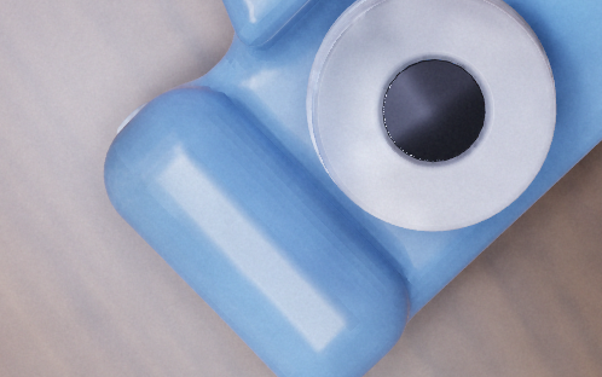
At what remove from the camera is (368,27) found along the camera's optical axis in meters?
0.18

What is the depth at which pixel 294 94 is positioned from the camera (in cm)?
20.7

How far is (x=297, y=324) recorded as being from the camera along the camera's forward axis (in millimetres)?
201

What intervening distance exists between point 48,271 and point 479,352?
0.07m

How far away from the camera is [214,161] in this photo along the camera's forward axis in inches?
7.81

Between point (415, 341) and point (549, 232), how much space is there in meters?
0.03

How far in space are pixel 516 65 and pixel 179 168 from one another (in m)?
0.05

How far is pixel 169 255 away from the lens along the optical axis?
0.20m

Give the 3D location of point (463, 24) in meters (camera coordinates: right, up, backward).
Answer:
(0.021, 0.021, -0.179)

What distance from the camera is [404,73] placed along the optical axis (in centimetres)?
18.1

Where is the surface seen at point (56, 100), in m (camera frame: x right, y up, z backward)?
(-0.040, 0.014, -0.230)

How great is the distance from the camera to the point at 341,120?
0.18 meters

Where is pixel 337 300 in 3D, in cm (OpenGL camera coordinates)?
(0.5, -1.6, -20.0)

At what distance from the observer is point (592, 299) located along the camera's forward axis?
0.755ft

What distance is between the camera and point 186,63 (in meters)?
0.23
